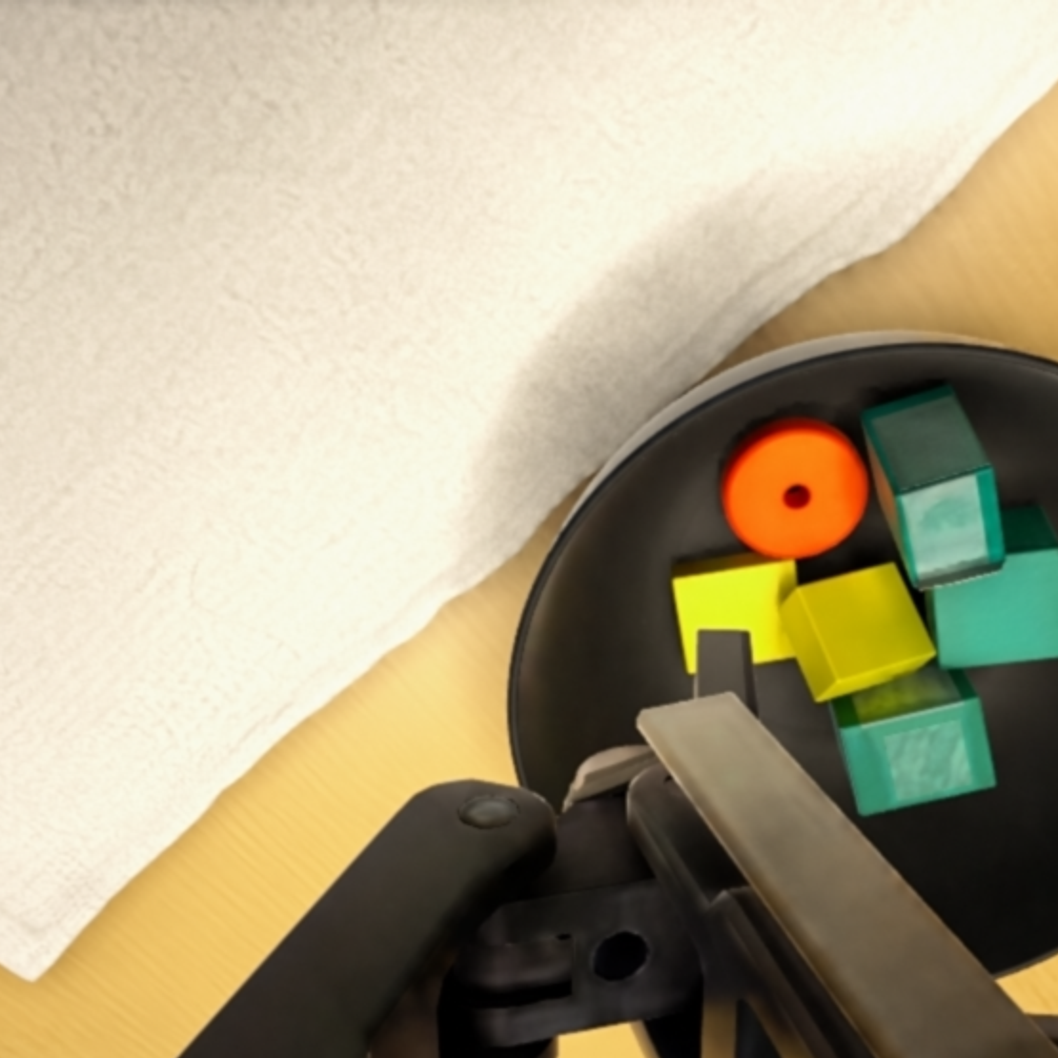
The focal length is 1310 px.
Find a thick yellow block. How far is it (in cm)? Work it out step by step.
Position in the image: (866, 612)
Edges: (794, 654), (914, 606)
Size in pixels = sqrt((914 - 794)**2 + (654 - 606)**2) = 129 px
Actual size ~ 3.3 cm
Depth = focal length * actual size / size in pixels = 1310 * 3.3 / 129 = 33.5 cm
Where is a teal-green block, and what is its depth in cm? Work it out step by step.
Position in the image: (919, 492)
Edges: (911, 394), (962, 581)
Size in pixels = sqrt((962 - 911)**2 + (581 - 394)**2) = 194 px
Actual size ~ 4.6 cm
Depth = focal length * actual size / size in pixels = 1310 * 4.6 / 194 = 31.1 cm
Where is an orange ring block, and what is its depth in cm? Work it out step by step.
Position in the image: (757, 458)
Edges: (742, 539), (845, 436)
Size in pixels = sqrt((845 - 742)**2 + (539 - 436)**2) = 146 px
Actual size ~ 3.6 cm
Depth = focal length * actual size / size in pixels = 1310 * 3.6 / 146 = 32.3 cm
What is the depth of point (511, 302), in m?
0.316
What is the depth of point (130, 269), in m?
0.310
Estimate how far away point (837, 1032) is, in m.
0.085
